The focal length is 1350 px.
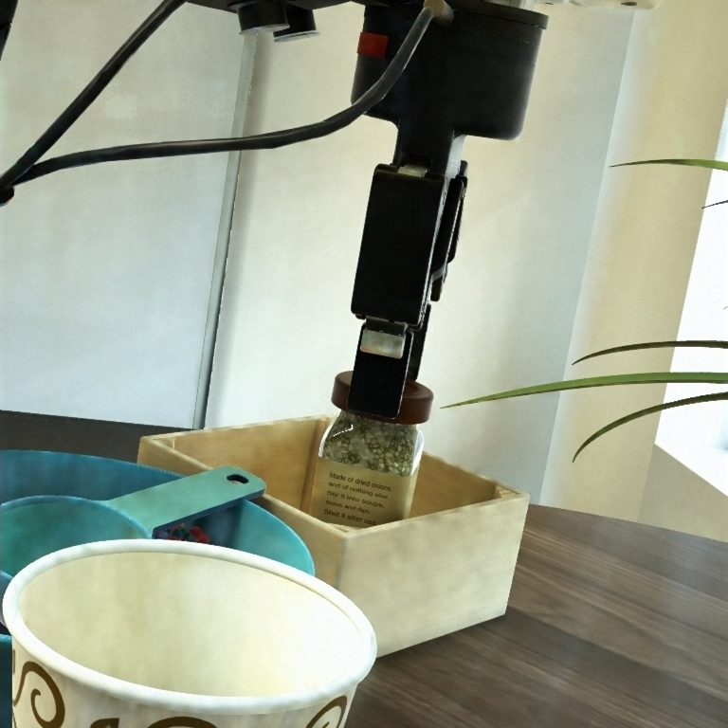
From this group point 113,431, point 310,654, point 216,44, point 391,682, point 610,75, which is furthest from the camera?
point 610,75

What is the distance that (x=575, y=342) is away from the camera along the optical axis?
7.162 ft

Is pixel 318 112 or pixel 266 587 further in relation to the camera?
pixel 318 112

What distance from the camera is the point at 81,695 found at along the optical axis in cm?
28.4

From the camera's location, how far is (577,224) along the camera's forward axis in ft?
7.07

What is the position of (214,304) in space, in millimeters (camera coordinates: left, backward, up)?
(226, -2041, 90)

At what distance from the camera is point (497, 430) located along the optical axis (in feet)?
7.27

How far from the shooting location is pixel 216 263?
2.02 meters

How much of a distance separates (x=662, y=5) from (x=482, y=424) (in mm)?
710

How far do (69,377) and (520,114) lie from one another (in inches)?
61.39

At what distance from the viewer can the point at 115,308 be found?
6.598 ft

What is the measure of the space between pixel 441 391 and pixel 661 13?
2.199 feet

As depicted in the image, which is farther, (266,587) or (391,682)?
(391,682)

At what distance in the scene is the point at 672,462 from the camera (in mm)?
1832

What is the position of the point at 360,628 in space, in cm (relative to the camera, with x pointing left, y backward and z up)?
(0.1, -32.9, -6.5)

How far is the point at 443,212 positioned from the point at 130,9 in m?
1.47

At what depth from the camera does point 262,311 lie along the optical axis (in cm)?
207.4
